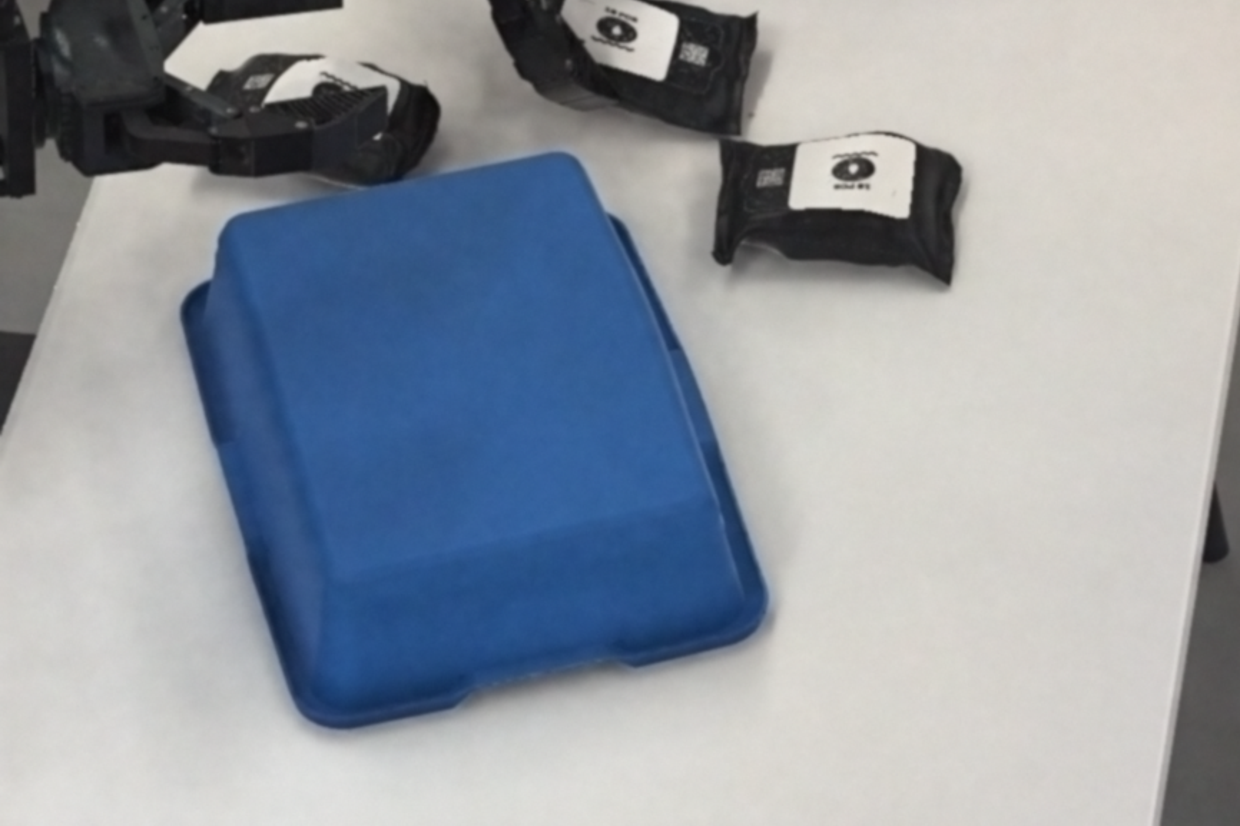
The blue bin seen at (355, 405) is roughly 0.24 meters across.
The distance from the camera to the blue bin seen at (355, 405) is 2.50 meters.
